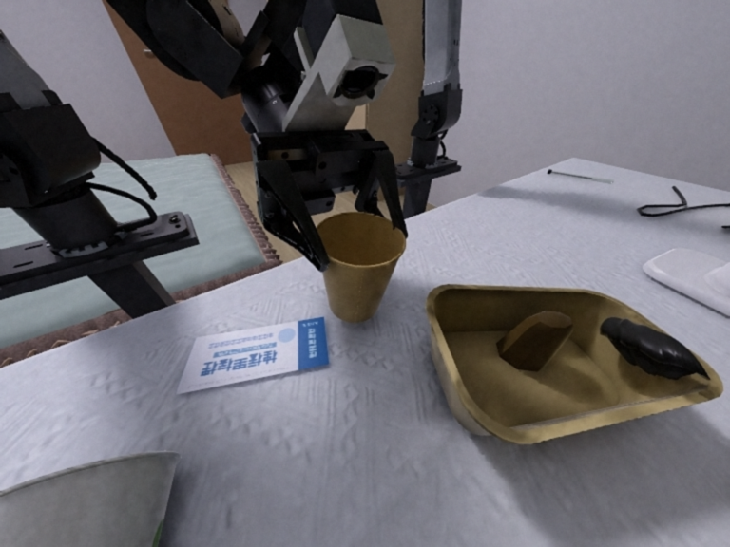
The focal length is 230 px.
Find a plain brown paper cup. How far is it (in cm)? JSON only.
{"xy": [354, 291], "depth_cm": 17.5}
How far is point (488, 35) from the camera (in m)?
1.36
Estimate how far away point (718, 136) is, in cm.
90.1
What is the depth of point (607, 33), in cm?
101.9
